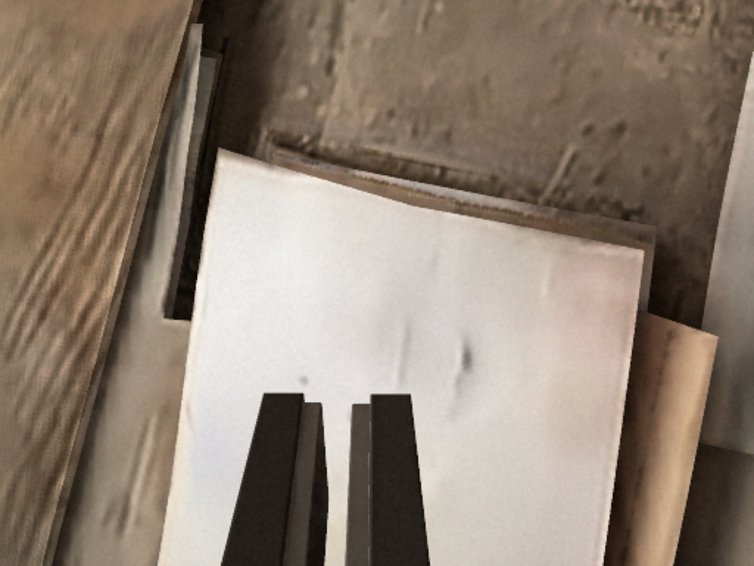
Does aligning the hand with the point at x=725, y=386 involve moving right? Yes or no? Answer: yes
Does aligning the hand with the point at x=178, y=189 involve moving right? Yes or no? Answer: no
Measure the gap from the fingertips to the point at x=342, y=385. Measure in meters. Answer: 0.105 meters
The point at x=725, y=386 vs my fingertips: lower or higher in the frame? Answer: higher
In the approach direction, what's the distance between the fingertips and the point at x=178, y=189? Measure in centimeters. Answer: 13.8 centimeters
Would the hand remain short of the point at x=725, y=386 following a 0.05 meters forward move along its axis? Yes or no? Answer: yes
